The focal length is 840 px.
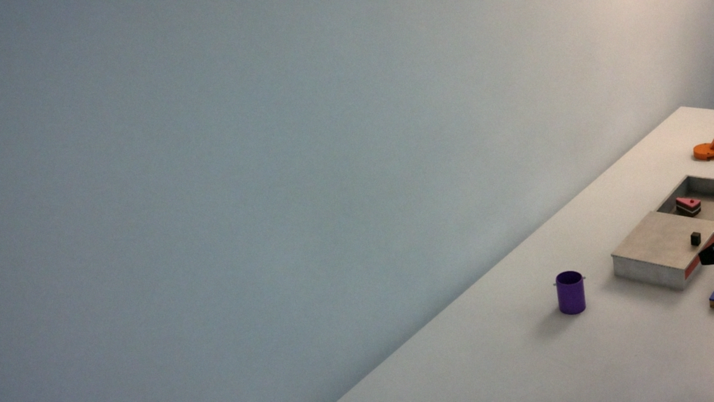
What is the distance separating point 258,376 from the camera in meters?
1.34

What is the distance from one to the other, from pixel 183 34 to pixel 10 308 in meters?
0.42

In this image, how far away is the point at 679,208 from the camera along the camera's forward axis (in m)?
1.79

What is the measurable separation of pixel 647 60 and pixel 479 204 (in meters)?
0.72

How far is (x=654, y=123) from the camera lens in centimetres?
218.6

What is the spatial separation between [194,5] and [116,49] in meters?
0.13

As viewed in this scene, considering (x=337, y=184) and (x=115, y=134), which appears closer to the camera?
(x=115, y=134)

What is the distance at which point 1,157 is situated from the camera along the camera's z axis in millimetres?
989

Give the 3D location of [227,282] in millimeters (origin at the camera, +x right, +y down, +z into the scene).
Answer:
(-195, 122, 1265)

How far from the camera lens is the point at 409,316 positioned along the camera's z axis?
5.238 feet

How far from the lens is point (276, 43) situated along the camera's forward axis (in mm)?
1251

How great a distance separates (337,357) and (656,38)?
1.22m

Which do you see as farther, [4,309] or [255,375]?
[255,375]

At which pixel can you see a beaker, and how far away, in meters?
(568, 281), 1.588 meters

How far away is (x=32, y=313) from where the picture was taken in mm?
1051

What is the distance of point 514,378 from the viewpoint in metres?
1.44

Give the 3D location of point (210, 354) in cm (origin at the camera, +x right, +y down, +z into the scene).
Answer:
(-22.1, 23.0, 126.6)
